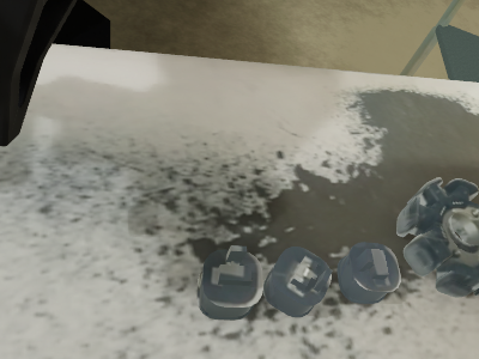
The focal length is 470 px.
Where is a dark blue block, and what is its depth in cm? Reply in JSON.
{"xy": [223, 299], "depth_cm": 22.9}
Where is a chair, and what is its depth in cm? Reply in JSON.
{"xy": [466, 61], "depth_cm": 100.5}
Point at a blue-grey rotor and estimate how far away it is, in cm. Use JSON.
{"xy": [478, 273], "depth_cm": 28.5}
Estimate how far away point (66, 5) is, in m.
0.178
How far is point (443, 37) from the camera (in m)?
1.029
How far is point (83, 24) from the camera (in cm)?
105.3
